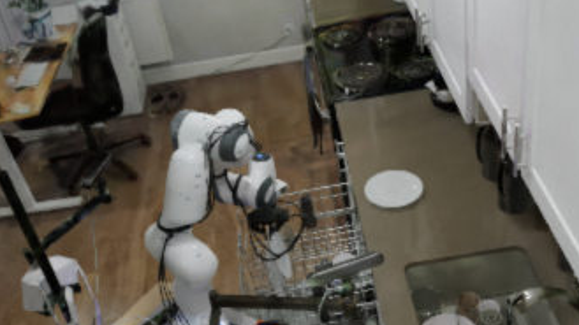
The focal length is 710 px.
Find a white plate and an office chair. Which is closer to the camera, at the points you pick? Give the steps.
White plate: at (405, 187), depth ~ 248.5 cm
Office chair: at (95, 102), depth ~ 398.4 cm
Comparison: 248.5 < 398.4
Answer: white plate
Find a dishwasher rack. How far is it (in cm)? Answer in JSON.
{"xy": [317, 288], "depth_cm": 238.3}
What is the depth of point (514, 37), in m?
1.42
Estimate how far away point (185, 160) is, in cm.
178.3
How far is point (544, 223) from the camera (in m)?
2.26
